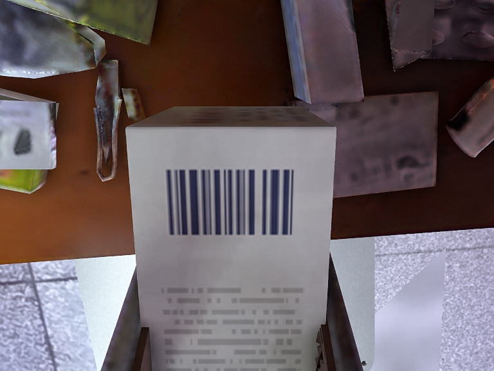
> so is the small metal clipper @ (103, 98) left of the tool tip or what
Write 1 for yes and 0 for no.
1
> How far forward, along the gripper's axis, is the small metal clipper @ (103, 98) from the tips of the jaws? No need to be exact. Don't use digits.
Eleven centimetres
